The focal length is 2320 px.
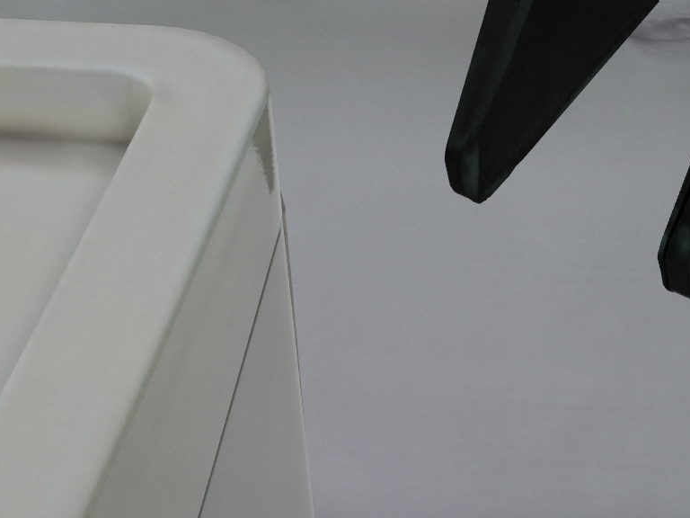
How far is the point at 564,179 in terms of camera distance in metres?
0.70

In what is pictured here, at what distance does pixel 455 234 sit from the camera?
688mm

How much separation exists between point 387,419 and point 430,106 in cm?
14.5

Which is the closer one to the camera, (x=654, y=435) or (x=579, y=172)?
(x=654, y=435)

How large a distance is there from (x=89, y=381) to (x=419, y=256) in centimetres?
44.0

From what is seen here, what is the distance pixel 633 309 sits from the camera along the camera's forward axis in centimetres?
65.6

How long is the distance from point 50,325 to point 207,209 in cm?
2.9

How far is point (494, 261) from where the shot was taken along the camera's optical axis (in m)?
0.68

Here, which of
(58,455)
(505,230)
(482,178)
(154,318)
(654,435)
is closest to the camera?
(58,455)

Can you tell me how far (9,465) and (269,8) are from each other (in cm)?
56.8

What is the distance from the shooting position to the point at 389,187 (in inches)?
27.87

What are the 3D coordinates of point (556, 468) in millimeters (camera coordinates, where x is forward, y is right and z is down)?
(609, 56, 55)

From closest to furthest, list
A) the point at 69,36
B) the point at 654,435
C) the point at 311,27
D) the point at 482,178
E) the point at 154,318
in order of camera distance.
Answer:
the point at 154,318 → the point at 69,36 → the point at 482,178 → the point at 654,435 → the point at 311,27

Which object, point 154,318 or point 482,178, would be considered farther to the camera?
point 482,178

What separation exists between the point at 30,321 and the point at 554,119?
0.487 ft

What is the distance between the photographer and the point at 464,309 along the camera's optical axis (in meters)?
0.66

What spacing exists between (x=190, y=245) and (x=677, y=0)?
532 mm

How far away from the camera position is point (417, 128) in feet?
2.40

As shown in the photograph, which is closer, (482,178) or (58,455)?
(58,455)

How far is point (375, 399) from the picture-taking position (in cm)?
63.4

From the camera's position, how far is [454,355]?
0.65m

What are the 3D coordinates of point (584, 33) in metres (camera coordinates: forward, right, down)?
(0.408, 0.042, -0.040)

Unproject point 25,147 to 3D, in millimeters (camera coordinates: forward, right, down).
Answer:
(316, -43, -15)
